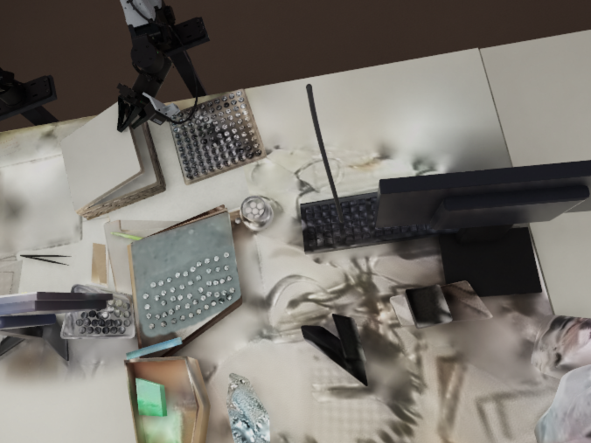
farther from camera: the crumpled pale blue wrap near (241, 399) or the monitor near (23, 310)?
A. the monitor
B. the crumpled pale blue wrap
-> B.
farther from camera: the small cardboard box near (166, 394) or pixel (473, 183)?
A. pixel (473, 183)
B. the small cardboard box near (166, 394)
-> B.
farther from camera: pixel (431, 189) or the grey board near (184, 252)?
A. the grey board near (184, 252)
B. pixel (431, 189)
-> A.
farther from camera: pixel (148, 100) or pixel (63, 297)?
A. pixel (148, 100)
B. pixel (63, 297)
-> A.
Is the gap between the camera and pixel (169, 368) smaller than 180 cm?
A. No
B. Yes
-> B.
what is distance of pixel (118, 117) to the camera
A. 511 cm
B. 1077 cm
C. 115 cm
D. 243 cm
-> C.
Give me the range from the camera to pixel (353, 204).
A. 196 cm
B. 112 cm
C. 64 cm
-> B.
